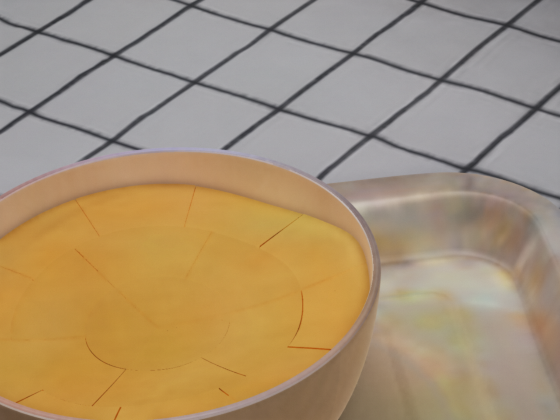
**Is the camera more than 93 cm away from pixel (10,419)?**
no

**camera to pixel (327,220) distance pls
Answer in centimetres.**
50.0

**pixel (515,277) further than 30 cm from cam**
yes

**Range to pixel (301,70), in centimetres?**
67.8

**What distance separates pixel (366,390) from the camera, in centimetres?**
51.7

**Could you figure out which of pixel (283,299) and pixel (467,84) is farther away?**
pixel (467,84)

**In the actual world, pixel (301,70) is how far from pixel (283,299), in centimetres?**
21.0

